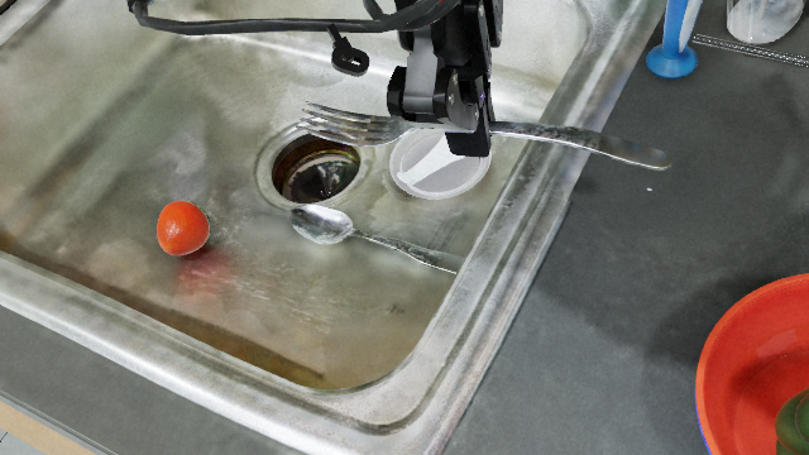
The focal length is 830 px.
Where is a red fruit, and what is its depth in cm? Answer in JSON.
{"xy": [182, 235], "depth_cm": 69.0}
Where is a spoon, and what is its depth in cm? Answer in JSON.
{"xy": [321, 228], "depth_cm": 71.2}
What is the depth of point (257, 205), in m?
0.745
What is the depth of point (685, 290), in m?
0.474
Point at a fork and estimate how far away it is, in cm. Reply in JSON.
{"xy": [642, 159], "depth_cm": 41.6}
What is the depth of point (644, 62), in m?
0.584
